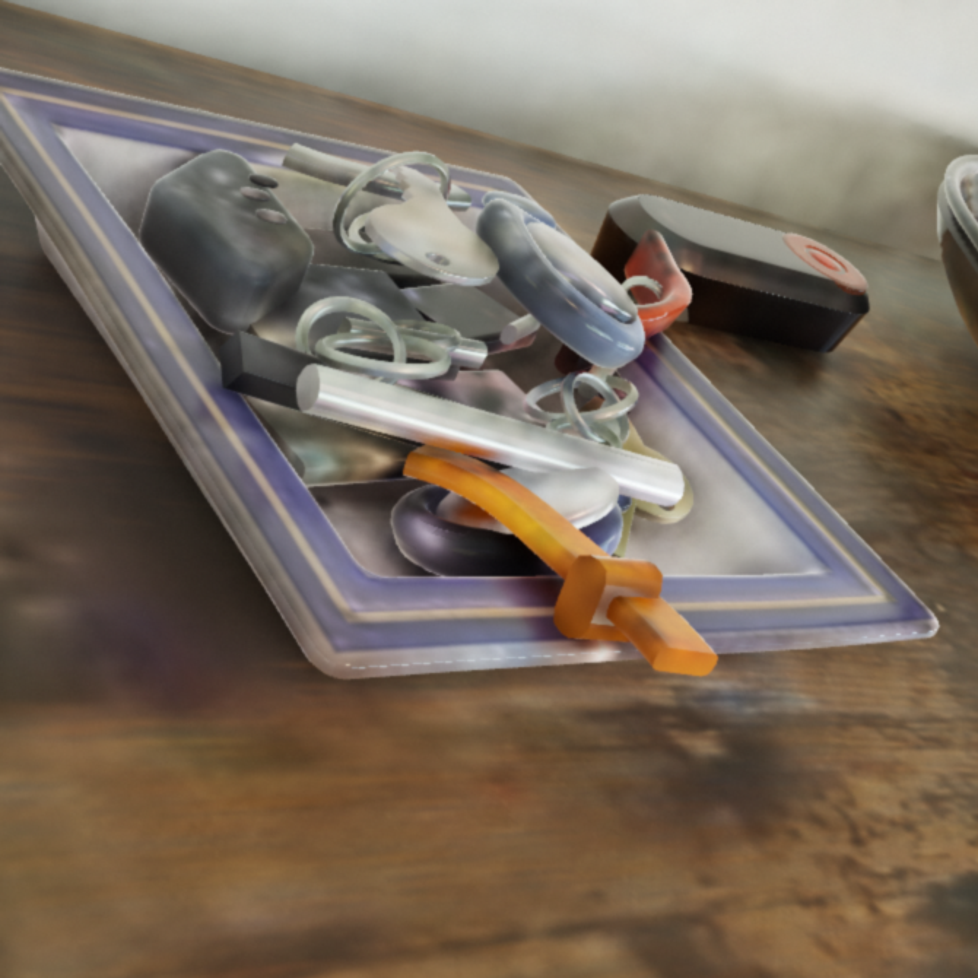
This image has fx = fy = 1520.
Work out how long the blue key tag seen at (511, 226) is. I need it in mm. Reply in plain English.
Measured along its longest side, the blue key tag seen at (511, 226) is about 39 millimeters.

